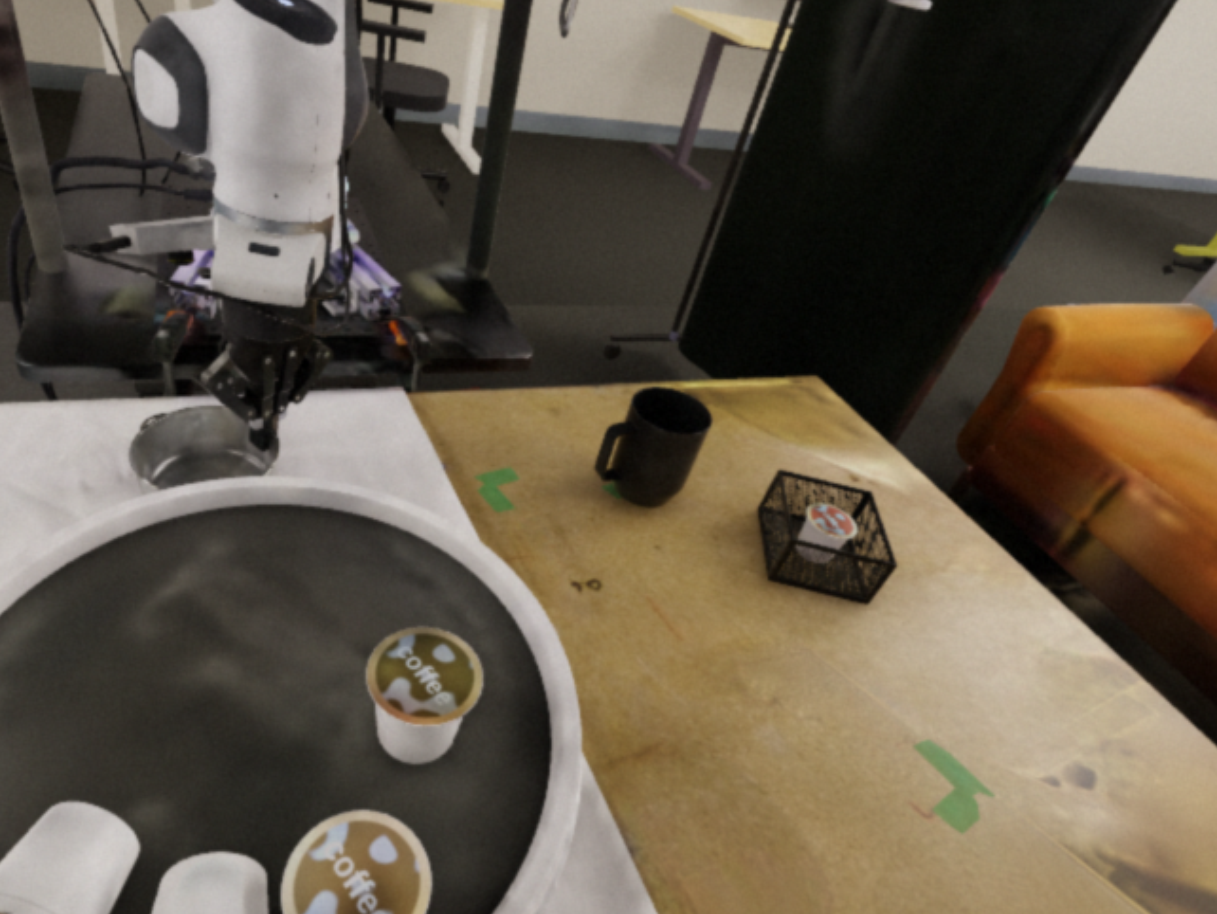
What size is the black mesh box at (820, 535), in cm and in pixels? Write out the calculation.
Physical size ≈ 13.1 cm
Edges: (758, 520), (892, 554)
Size in the image = sqrt((892 - 758)^2 + (554 - 520)^2) = 138 px
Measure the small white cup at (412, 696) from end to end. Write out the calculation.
Physical size ≈ 5.9 cm
Edges: (383, 747), (450, 633)
Size in the image = sqrt((450 - 383)^2 + (747 - 633)^2) = 132 px
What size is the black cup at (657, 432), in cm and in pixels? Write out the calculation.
Physical size ≈ 12.4 cm
Edges: (625, 498), (679, 390)
Size in the image = sqrt((679 - 625)^2 + (498 - 390)^2) = 121 px
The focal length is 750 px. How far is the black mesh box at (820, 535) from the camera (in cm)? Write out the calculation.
Distance from the camera = focal length * physical size / size in the image = 750 * 13.1 / 138 = 71.2 cm
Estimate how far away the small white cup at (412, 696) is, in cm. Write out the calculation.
Distance from the camera = focal length * physical size / size in the image = 750 * 5.9 / 132 = 33.5 cm
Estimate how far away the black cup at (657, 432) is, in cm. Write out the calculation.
Distance from the camera = focal length * physical size / size in the image = 750 * 12.4 / 121 = 76.9 cm
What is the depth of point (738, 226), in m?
2.175
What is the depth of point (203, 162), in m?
0.929
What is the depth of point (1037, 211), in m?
1.463
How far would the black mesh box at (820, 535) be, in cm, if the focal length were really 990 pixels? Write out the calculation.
Distance from the camera = focal length * physical size / size in the image = 990 * 13.1 / 138 = 94.0 cm
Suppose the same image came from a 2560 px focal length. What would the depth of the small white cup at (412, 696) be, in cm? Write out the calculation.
Distance from the camera = focal length * physical size / size in the image = 2560 * 5.9 / 132 = 114.4 cm
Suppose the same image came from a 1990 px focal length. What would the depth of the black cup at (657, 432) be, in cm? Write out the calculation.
Distance from the camera = focal length * physical size / size in the image = 1990 * 12.4 / 121 = 203.9 cm
